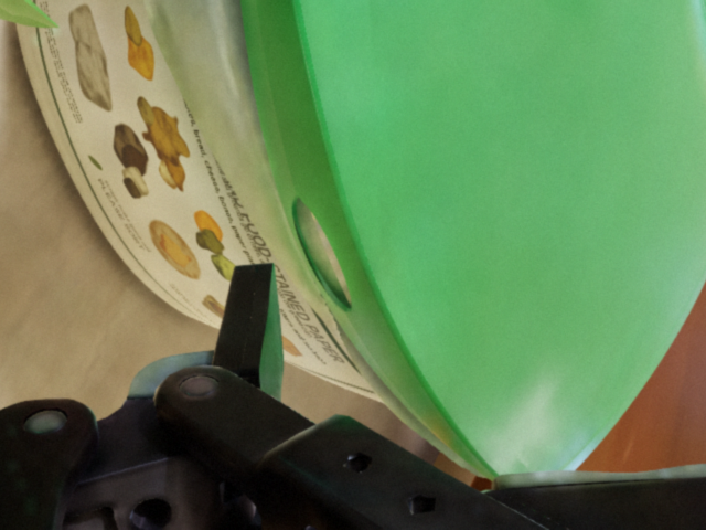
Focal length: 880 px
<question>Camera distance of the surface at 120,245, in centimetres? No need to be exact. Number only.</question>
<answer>41</answer>
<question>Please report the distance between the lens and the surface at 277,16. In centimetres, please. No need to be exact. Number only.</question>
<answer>23</answer>
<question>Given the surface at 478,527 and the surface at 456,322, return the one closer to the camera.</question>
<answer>surface at 478,527</answer>
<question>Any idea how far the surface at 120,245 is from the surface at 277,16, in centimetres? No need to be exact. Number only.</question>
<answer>21</answer>
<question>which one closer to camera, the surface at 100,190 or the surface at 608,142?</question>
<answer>surface at 608,142</answer>
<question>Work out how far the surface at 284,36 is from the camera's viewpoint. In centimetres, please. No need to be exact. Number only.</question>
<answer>23</answer>
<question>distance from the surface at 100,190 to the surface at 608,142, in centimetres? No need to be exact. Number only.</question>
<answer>21</answer>
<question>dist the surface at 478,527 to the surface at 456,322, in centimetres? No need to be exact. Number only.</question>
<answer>19</answer>
